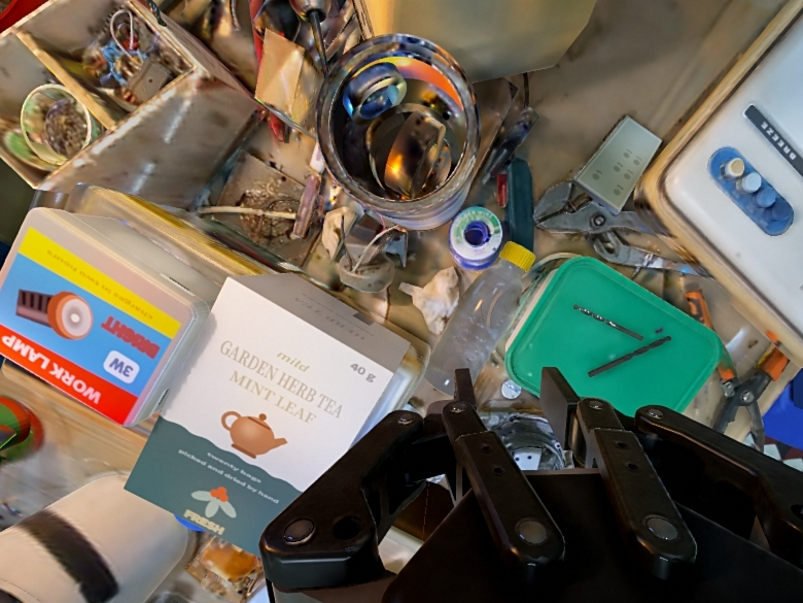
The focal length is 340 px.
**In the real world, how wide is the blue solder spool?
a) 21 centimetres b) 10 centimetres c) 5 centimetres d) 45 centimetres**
c)

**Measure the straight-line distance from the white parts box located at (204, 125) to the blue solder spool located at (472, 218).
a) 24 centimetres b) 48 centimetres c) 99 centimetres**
a)

